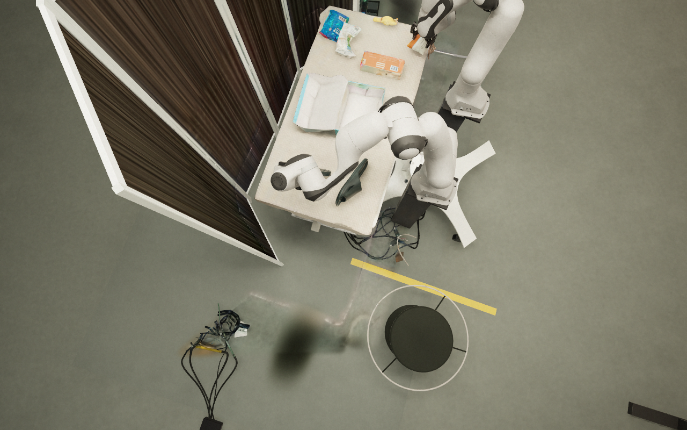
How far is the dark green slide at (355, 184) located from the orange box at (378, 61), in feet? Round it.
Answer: About 2 feet.
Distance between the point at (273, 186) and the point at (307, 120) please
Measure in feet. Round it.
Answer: Looks like 2 feet.
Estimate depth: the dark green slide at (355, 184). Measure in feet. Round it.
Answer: Close to 5 feet.
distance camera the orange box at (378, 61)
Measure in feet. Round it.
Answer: The orange box at (378, 61) sits about 6 feet away.
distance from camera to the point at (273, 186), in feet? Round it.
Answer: It's about 4 feet away.
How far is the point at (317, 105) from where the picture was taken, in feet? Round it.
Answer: Estimated at 6 feet.
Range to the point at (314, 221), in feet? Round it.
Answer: The depth is 8 feet.
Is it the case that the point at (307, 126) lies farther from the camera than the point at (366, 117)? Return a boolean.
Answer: True
